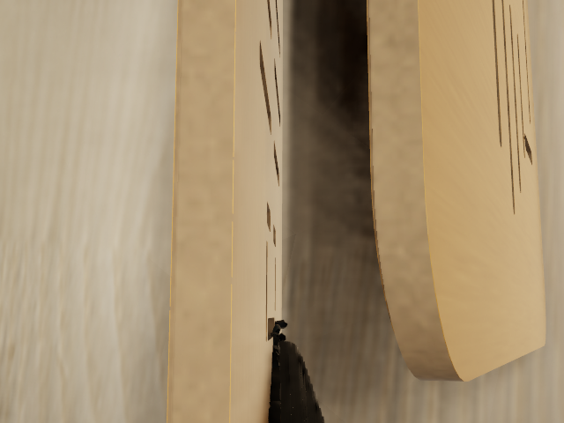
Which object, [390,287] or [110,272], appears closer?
[390,287]

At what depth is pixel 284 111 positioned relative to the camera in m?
0.202

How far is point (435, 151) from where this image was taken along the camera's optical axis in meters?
0.056

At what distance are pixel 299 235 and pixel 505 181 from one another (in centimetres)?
9.6

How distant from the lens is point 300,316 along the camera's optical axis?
0.193m

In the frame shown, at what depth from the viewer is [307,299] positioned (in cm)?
19.3

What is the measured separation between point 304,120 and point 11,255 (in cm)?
9.3

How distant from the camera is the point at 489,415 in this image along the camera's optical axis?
0.588ft

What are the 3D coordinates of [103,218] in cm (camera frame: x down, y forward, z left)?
(0.2, 20.9, 5.0)

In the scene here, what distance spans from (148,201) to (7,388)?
6.5 cm

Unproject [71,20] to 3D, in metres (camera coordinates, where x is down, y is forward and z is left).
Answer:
(-0.057, 0.221, 0.063)

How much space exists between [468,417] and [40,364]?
0.382ft

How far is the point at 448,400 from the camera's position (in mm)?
182

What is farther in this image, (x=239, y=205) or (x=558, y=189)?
(x=558, y=189)

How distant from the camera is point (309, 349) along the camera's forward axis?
191 millimetres

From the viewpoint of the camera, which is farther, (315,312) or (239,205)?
(315,312)

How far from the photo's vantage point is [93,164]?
0.212 m
